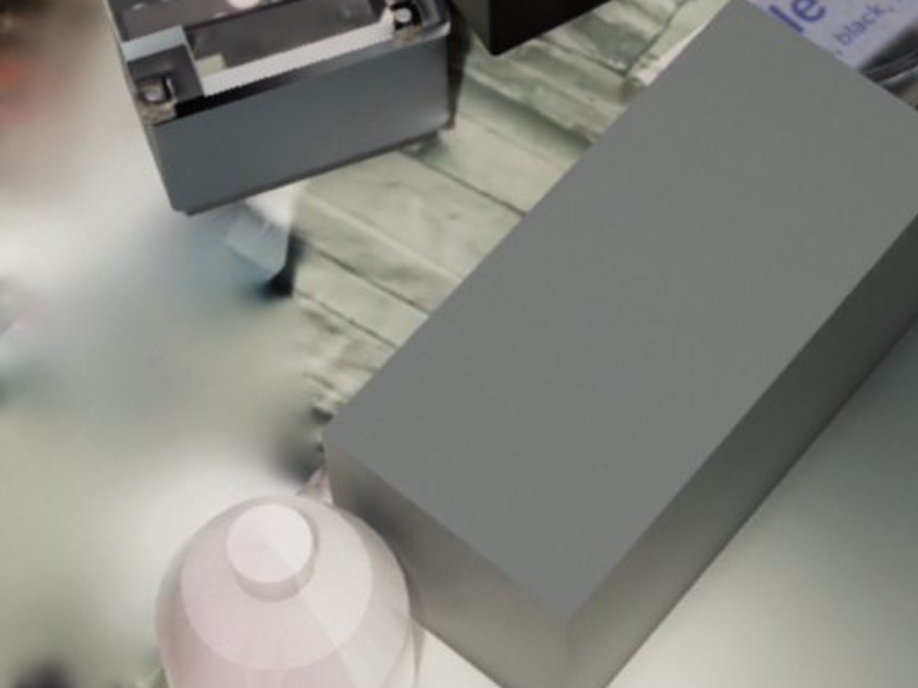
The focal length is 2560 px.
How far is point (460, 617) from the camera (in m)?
0.847
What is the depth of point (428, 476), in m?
0.795
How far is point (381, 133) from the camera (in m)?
0.958
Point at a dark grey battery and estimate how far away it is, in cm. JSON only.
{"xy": [322, 24], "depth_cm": 89.2}
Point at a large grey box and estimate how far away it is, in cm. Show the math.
Position in the image: (771, 198)
Opposite edges: (413, 619), (867, 79)
Apparent size = √((867 - 413)² + (619 - 79)²) = 705 px
Actual size ≈ 23.8 cm
Depth = focal length × actual size / apparent size = 2560 × 23.8 / 705 = 86.4 cm
